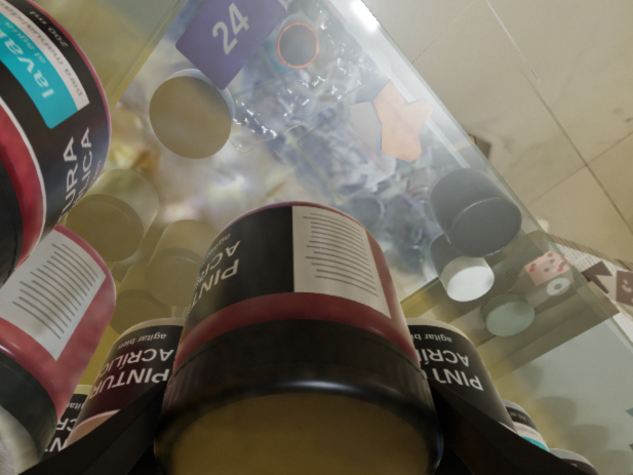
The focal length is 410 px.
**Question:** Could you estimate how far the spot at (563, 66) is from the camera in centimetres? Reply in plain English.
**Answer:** About 109 cm from the camera.

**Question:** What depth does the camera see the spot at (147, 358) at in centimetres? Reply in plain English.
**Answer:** Looks like 15 cm.

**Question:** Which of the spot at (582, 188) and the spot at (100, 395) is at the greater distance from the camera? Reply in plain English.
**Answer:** the spot at (582, 188)

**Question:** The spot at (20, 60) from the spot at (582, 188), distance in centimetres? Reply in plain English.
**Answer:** I get 146 cm.

